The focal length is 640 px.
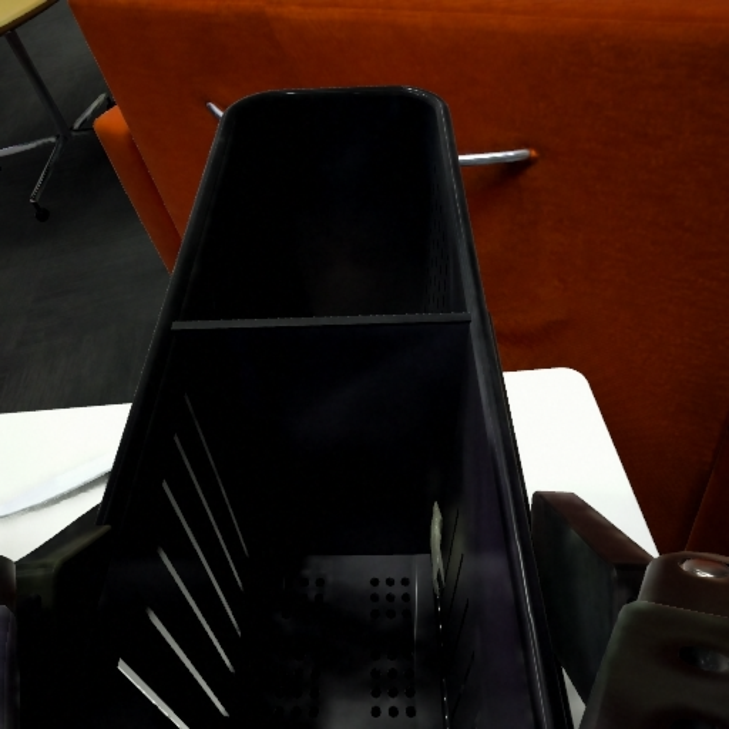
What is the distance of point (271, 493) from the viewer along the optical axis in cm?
16.3

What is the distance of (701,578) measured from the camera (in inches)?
2.56

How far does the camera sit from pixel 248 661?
0.168m

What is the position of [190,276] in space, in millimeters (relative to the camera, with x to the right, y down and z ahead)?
(-36, -18, 131)

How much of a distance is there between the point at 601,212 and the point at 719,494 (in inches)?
12.46

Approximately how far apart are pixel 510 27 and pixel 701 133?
137 millimetres

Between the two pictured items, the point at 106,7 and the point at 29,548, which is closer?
the point at 29,548

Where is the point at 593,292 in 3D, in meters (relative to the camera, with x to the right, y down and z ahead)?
(0.188, -0.059, 0.530)

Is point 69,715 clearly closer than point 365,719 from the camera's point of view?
Yes

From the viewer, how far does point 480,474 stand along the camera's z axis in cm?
11.0

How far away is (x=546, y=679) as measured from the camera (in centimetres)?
7.6

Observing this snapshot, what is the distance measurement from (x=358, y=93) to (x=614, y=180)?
0.324 metres

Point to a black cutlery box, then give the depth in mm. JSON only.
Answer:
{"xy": [255, 473], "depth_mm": 156}

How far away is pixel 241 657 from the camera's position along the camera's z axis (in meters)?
0.169

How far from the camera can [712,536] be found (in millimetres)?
658

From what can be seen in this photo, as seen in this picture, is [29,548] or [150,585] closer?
[150,585]

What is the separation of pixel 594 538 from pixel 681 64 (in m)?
0.380

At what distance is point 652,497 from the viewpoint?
0.676 metres
